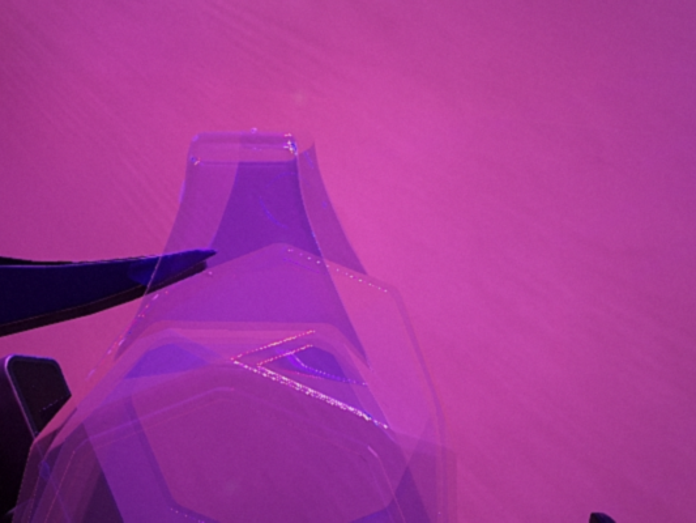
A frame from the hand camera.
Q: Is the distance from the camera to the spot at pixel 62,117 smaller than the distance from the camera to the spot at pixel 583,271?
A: nope
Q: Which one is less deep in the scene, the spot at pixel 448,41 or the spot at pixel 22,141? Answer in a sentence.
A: Of the spot at pixel 22,141 and the spot at pixel 448,41, the one nearer the lens is the spot at pixel 448,41.
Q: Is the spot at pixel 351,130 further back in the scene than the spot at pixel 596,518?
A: yep
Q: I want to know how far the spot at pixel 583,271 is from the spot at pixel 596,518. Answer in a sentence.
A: In the real scene, the spot at pixel 583,271 and the spot at pixel 596,518 are separated by 229mm, point to point.
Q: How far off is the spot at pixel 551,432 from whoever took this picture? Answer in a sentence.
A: Along the camera's viewing axis, the spot at pixel 551,432 is 297mm out.
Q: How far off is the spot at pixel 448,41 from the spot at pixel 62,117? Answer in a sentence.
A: distance from the spot at pixel 62,117 to the spot at pixel 448,41 is roughly 238mm
